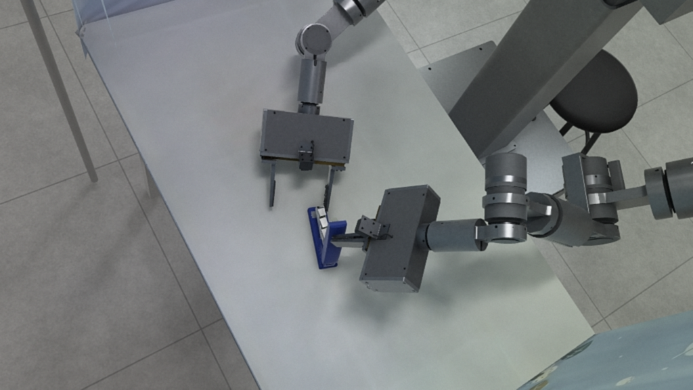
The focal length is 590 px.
[INFO] range offset the point at (105, 351) behind the blue stapler at (325, 253): 0.59 m.
[INFO] farther of the point at (687, 226) and the point at (550, 363): The point at (687, 226).
[INFO] the point at (608, 283) observed depth: 2.09 m.
[INFO] depth to the point at (343, 351): 1.04 m.
[INFO] nearest to cam (the point at (181, 83)|the point at (641, 136)): The point at (181, 83).
